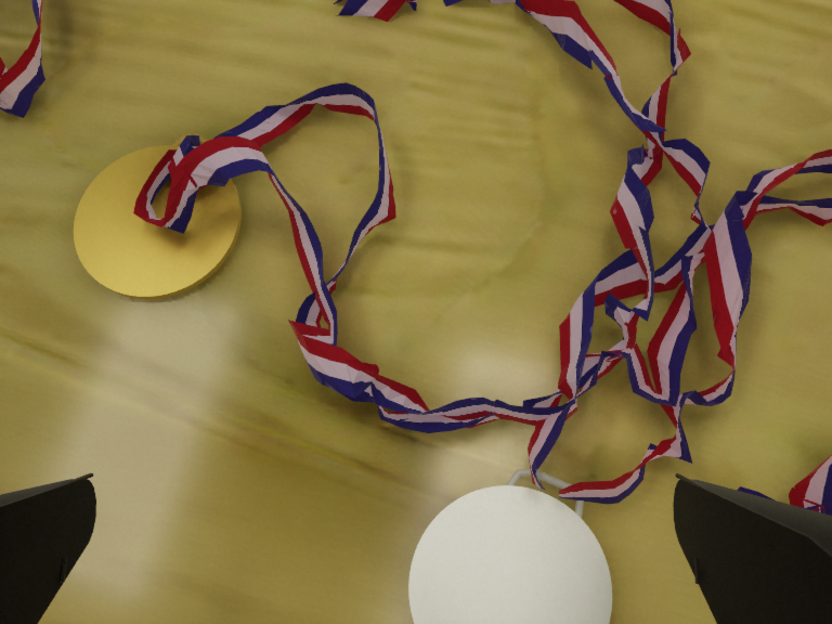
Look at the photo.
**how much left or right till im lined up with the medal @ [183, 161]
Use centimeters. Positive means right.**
-4.5

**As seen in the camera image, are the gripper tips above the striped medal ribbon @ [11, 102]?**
no

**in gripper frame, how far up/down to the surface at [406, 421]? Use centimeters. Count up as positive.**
-1.1

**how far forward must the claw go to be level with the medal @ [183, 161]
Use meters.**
0.078

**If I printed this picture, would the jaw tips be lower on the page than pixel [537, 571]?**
no

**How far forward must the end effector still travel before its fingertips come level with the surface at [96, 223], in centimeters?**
9.5

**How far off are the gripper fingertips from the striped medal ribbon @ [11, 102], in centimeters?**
15.7

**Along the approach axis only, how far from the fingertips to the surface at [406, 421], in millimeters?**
65

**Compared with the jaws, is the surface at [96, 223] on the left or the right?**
left

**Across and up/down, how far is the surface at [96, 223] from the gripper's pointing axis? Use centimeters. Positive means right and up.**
(-7.0, 2.8)

